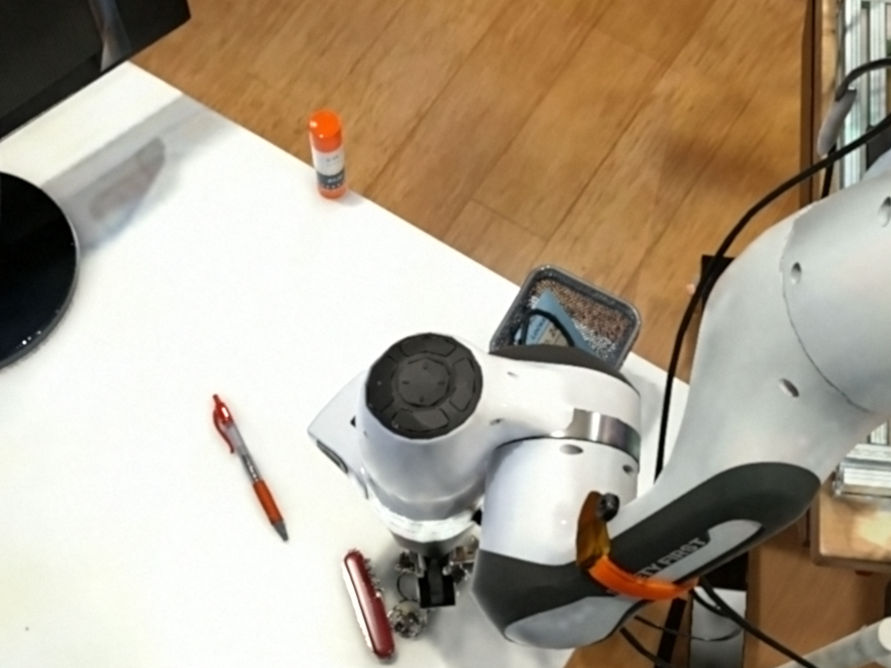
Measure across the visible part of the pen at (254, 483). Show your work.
Real span ≈ 14.6 cm
Edge pixels: (210, 393), (283, 542)
Span in the image = sqrt((283 - 210)^2 + (542 - 393)^2) = 166 px
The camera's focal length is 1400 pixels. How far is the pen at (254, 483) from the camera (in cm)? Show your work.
Distance from the camera = focal length * real span / span in the image = 1400 * 14.6 / 166 = 123.1 cm
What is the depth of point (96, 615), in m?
1.116
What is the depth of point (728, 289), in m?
0.684
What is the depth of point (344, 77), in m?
2.175
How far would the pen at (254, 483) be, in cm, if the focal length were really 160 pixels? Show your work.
Distance from the camera = focal length * real span / span in the image = 160 * 14.6 / 166 = 14.1 cm
